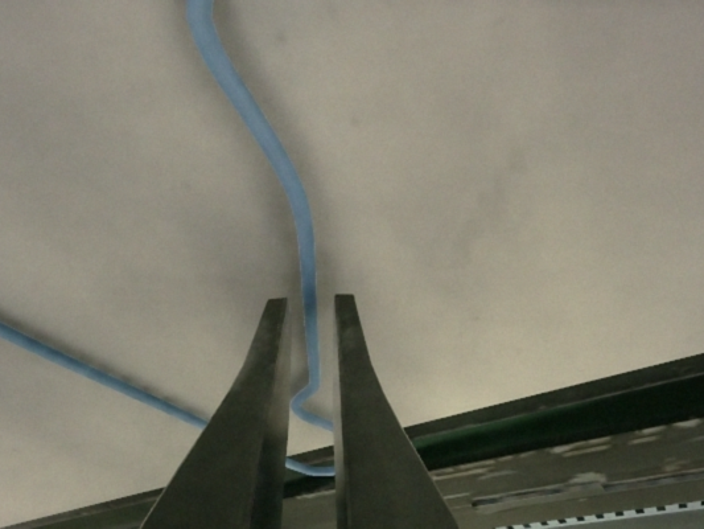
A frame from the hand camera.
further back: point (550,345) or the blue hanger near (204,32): point (550,345)
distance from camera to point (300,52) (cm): 7.5
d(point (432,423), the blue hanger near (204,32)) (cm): 19.9
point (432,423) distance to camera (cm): 20.7
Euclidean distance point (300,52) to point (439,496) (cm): 8.4
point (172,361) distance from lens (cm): 14.4
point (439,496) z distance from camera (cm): 6.6
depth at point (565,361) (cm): 14.8
